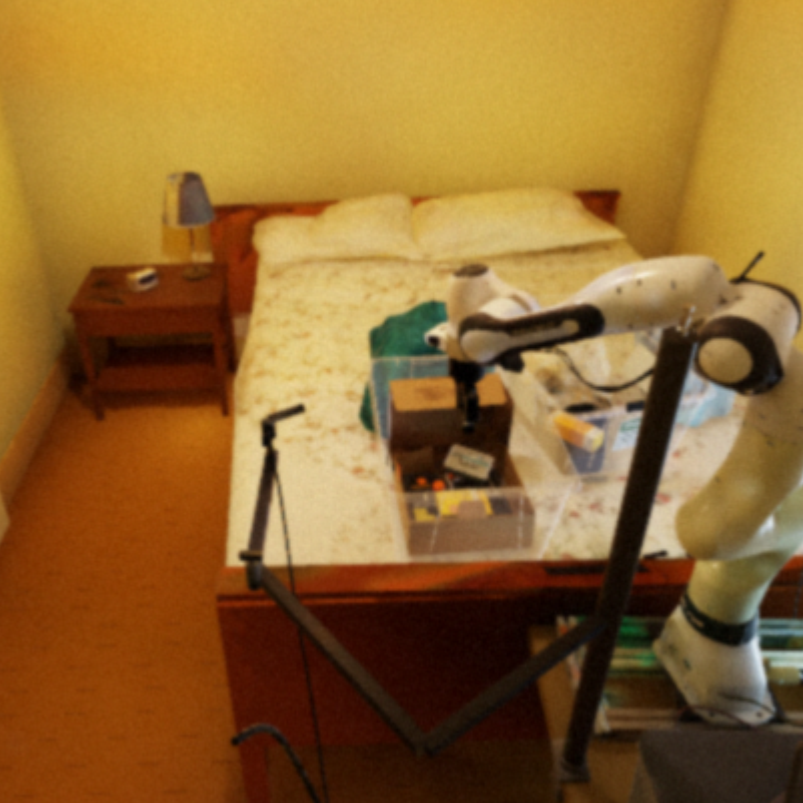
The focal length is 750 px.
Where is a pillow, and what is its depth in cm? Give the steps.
Position in the image: (477, 215)
Edges: (412, 232), (590, 212)
Span in pixels = sqrt((590 - 412)**2 + (232 - 212)**2) = 179 px
Physical span ~ 75.3 cm
Distance = focal length * physical span / span in pixels = 750 * 75.3 / 179 = 315.5 cm
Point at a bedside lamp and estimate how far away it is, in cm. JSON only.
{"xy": [181, 213], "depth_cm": 315.9}
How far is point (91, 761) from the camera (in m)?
2.09
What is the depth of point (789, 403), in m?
1.05
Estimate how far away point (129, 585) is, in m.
2.64
